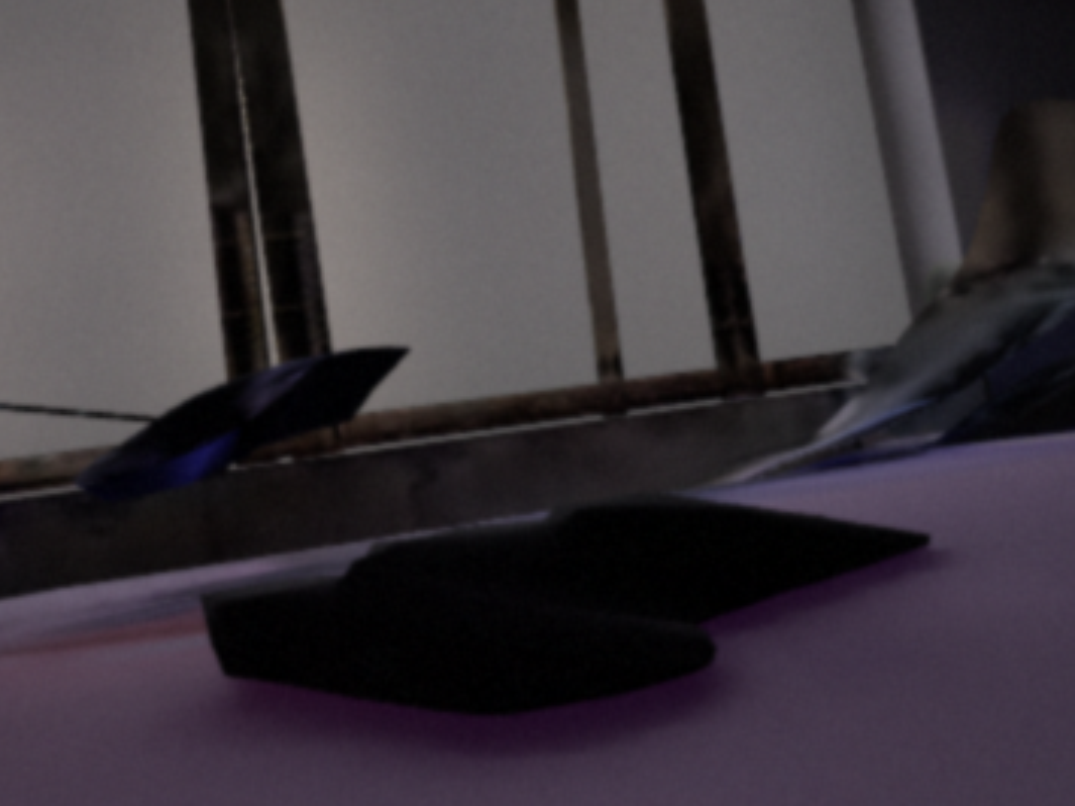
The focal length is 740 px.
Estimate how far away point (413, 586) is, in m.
0.136
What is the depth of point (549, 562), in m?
0.160
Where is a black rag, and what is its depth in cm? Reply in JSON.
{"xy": [473, 640], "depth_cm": 11.2}
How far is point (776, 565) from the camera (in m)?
0.163
